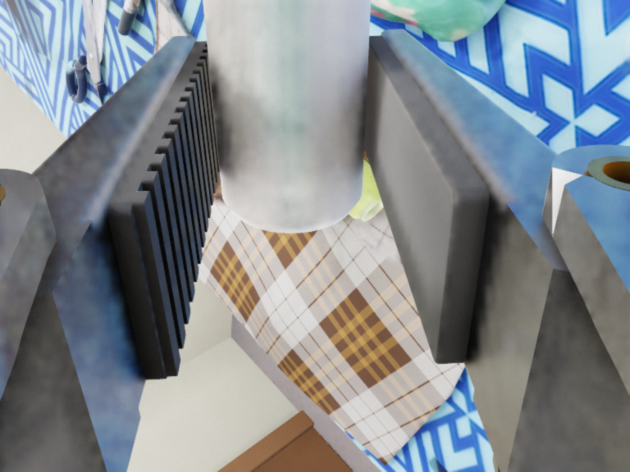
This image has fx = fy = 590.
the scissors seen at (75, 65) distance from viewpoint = 522 millimeters
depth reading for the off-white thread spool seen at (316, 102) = 88 millimeters
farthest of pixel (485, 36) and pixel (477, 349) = pixel (485, 36)
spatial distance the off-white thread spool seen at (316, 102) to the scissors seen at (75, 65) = 502 millimeters
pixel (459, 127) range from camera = 62 millimeters
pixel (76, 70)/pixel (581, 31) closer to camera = pixel (581, 31)
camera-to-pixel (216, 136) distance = 99 millimeters
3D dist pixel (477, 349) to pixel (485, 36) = 203 millimeters
